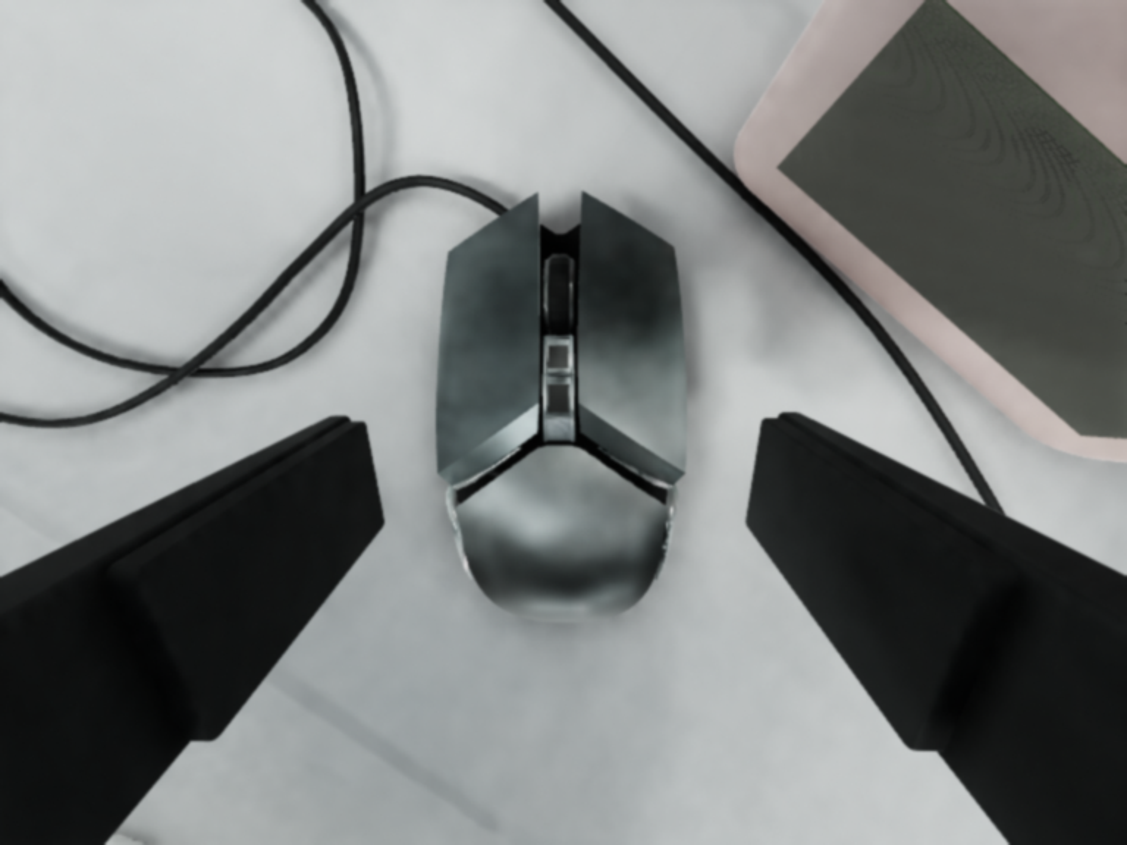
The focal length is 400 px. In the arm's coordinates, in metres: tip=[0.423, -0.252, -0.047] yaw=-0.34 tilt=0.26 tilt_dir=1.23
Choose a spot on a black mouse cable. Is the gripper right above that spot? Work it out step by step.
Black mouse cable: at (198, 360)
Going straight down, the gripper lands at: (564, 458)
Gap right in the image ≈ -0.111 m
Gap up in the image ≈ 0.026 m
Image right, in the arm's axes = (cos(yaw), sin(yaw)) = (cos(-0.34), sin(-0.34)) = (0.943, -0.333)
Image up, in the arm's axes = (-sin(yaw), cos(yaw)) = (0.333, 0.943)
Move = gap right × image right + gap up × image up = -0.111 × (0.943, -0.333) + 0.026 × (0.333, 0.943) = (-0.096, 0.061) m
New position = tip + move = (0.423, -0.252) + (-0.096, 0.061) = (0.327, -0.191) m
Distance to move = √((-0.096)² + 0.061²) = 0.114 m
Lined up (within 0.02 m)? 0.114 ≥ 0.02, so no
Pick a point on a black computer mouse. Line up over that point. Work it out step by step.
Black computer mouse: at (595, 304)
Going straight down, the gripper lands at: (564, 458)
Gap right in the image ≈ 0.007 m
Gap up in the image ≈ 0.037 m
Image right, in the arm's axes = (cos(yaw), sin(yaw)) = (cos(-0.34), sin(-0.34)) = (0.943, -0.333)
Image up, in the arm's axes = (-sin(yaw), cos(yaw)) = (0.333, 0.943)
Move = gap right × image right + gap up × image up = 0.007 × (0.943, -0.333) + 0.037 × (0.333, 0.943) = (0.019, 0.033) m
New position = tip + move = (0.423, -0.252) + (0.019, 0.033) = (0.442, -0.219) m
Distance to move = √(0.019² + 0.033²) = 0.038 m
Lined up before the move (within 0.02 m)? 0.038 ≥ 0.02, so no
